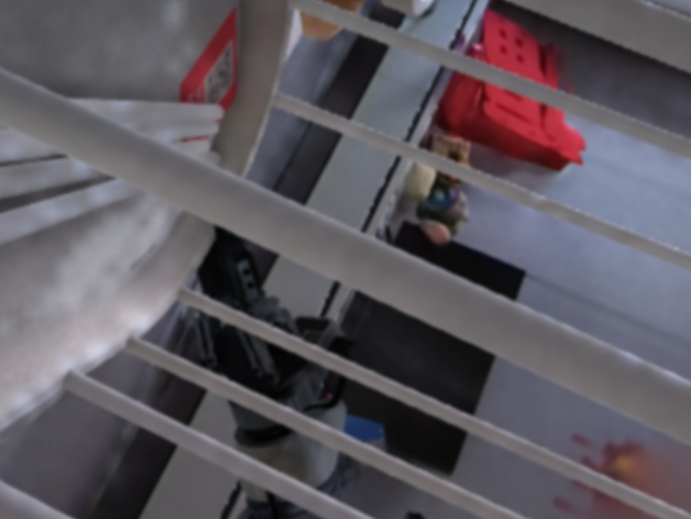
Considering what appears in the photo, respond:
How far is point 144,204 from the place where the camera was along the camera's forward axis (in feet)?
1.571

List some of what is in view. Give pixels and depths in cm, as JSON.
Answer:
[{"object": "white rod", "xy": [97, 396], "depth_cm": 38.5}]

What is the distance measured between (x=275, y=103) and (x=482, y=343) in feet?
1.460

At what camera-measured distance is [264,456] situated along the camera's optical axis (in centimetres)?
59.2

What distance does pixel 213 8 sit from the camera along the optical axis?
0.457 m

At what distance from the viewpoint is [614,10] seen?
179 mm

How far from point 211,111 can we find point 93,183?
11.9 centimetres

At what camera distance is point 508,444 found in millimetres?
524

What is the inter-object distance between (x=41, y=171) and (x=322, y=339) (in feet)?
1.228

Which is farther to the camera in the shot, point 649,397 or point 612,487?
point 612,487

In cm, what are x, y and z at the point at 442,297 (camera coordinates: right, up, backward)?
(1.6, -0.6, -14.1)

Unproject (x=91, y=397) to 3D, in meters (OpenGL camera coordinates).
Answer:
(-0.122, -0.067, -0.386)

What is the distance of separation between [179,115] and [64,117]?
0.279 m

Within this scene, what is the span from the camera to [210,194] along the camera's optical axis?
0.145 meters

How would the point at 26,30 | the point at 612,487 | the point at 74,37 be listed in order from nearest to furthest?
the point at 26,30 → the point at 74,37 → the point at 612,487

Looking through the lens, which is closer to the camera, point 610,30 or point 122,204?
point 610,30

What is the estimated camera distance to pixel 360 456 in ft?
1.499

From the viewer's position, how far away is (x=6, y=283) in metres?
0.347
